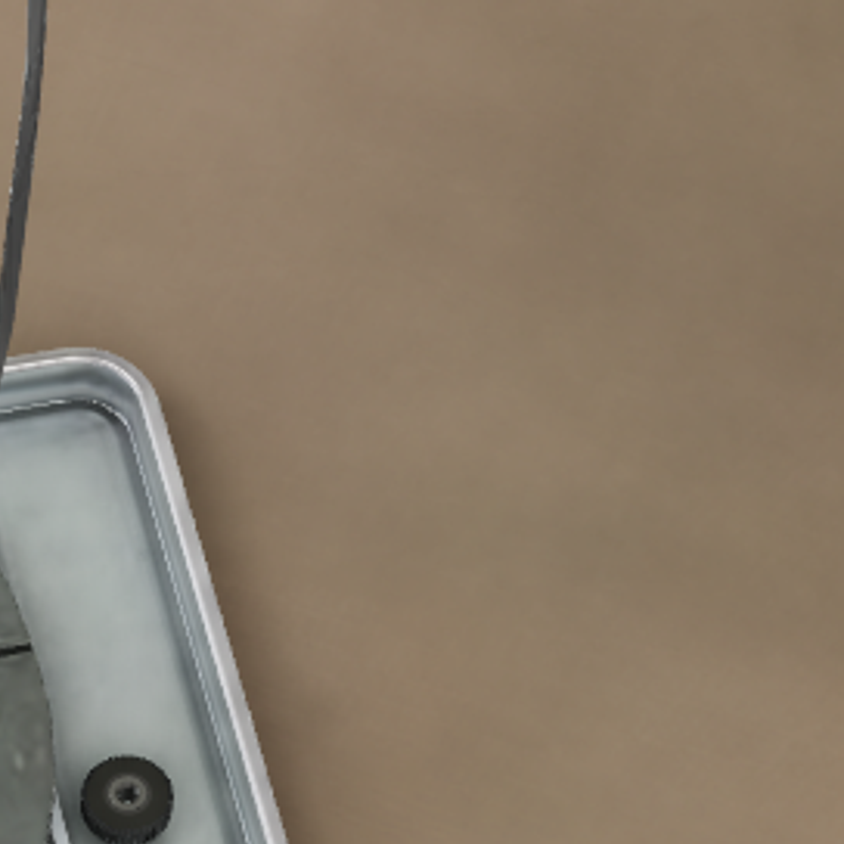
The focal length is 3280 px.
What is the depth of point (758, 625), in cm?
78.9
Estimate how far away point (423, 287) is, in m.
0.824
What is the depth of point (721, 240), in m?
0.843
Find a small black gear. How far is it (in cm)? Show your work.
Location: (107, 795)
Endpoints: (81, 800), (173, 800)
Apparent size = 173 - 81 = 92 px
Physical size ≈ 2.0 cm
Distance from the camera = focal length * physical size / apparent size = 3280 * 2.0 / 92 = 71.3 cm
